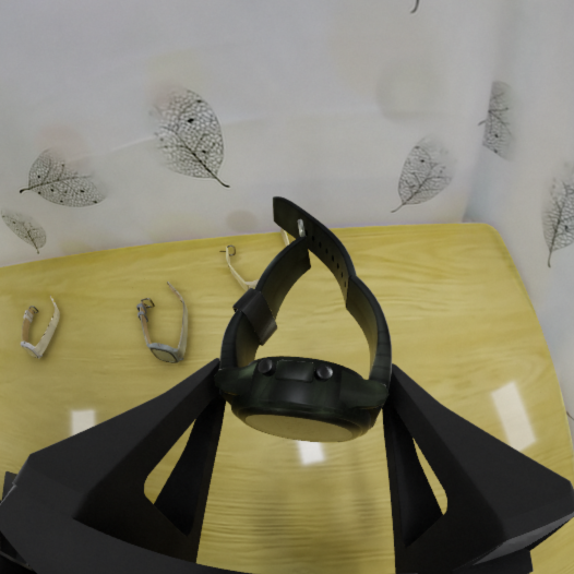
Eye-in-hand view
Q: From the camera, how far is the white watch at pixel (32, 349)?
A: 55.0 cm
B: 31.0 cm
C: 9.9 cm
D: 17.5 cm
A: B
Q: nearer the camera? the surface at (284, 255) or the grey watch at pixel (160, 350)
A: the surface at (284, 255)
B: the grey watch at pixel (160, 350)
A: A
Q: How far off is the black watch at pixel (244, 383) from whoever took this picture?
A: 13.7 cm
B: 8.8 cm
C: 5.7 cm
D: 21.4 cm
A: B
